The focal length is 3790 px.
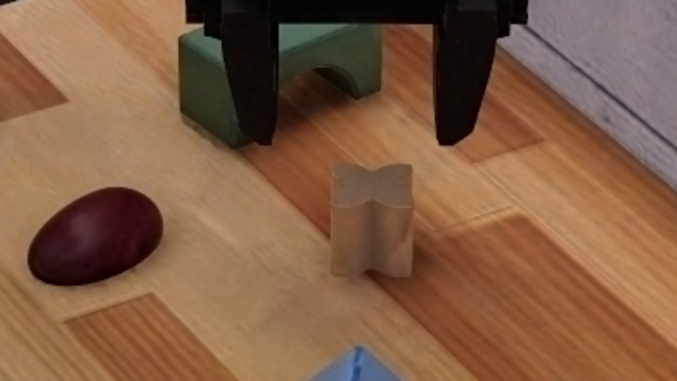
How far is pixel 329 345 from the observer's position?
111.3 cm

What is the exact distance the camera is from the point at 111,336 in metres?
1.116

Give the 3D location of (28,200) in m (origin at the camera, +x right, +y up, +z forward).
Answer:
(-0.096, -0.003, 1.176)

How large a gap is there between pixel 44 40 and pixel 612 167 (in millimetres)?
198

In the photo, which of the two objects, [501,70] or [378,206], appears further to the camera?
[501,70]

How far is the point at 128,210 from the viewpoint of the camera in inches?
45.19

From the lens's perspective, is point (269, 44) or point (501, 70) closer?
point (269, 44)

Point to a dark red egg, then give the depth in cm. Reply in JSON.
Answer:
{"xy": [97, 224], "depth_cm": 114.2}

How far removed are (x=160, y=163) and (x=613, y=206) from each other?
5.64 inches

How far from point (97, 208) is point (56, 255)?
0.021 m

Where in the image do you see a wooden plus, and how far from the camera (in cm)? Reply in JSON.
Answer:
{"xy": [362, 203], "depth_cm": 113.0}

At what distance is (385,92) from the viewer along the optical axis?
4.039 ft

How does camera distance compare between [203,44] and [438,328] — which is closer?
[438,328]

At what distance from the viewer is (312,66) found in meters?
1.205

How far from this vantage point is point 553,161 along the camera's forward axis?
3.928 ft

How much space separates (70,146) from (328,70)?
0.089m

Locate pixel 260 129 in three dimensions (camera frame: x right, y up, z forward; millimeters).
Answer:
(-23, 18, 1114)

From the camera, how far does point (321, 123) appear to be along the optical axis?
1.215m

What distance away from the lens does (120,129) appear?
1.211 m
